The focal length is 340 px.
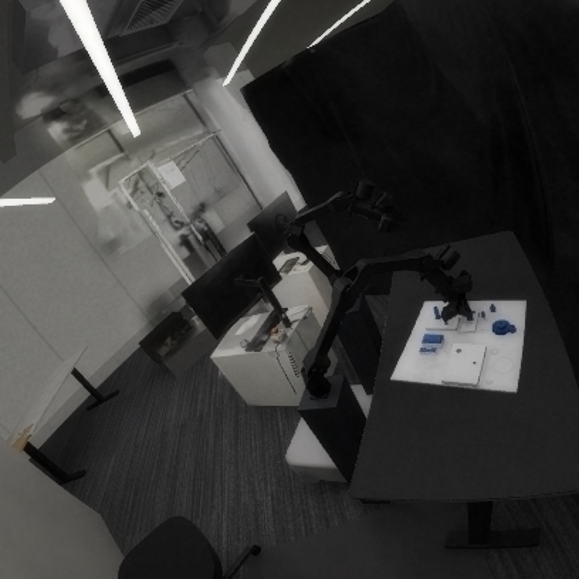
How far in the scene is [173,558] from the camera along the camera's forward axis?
37.63 inches

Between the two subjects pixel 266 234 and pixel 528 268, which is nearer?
pixel 528 268

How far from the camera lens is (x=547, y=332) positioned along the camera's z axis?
800 mm

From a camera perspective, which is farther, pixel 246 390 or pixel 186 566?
pixel 246 390

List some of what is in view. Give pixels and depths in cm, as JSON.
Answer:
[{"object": "monitor", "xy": [227, 287], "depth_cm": 201.1}, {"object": "white board", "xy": [484, 364], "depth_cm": 83.1}, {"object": "stool", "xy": [182, 571], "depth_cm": 89.2}]

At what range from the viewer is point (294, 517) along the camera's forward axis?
4.656 ft

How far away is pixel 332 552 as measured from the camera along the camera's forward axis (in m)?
1.169

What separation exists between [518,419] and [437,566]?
811 mm

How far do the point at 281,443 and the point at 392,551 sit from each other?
993mm

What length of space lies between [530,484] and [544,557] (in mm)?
764

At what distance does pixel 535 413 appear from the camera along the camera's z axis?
0.629m

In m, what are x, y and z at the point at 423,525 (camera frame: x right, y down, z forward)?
(0.603, 0.961, 1.107)

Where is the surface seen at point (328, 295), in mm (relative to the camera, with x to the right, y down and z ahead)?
(306, 47, 2659)

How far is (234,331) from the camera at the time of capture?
230.7 cm

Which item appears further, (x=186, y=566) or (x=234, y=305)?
(x=234, y=305)

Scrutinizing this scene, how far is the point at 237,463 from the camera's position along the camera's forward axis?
75.48 inches

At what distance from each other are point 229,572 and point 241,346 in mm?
1296

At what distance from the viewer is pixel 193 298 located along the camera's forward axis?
1905 mm
